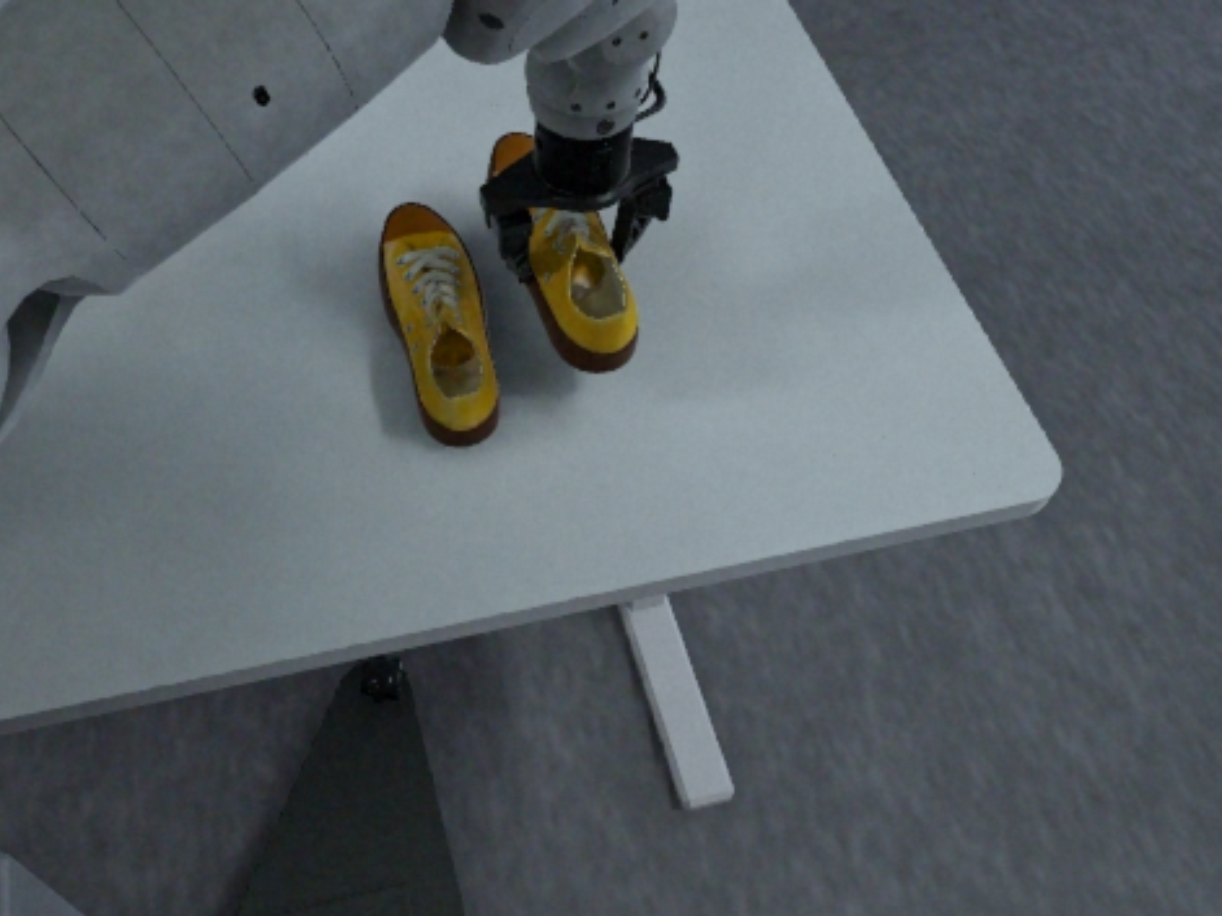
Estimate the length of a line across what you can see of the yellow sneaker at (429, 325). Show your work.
Actual size ≈ 7.6 cm
Opposite edges: (397, 334), (487, 312)
Size in the image = √((487 − 397)² + (334 − 312)²) = 93 px
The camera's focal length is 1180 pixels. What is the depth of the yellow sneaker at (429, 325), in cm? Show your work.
Depth = focal length × actual size ÷ size in the image = 1180 × 7.6 ÷ 93 = 96.4 cm
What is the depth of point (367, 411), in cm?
94.9
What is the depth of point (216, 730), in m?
1.589
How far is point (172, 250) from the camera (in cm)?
39.6
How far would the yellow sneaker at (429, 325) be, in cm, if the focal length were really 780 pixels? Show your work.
Depth = focal length × actual size ÷ size in the image = 780 × 7.6 ÷ 93 = 63.7 cm
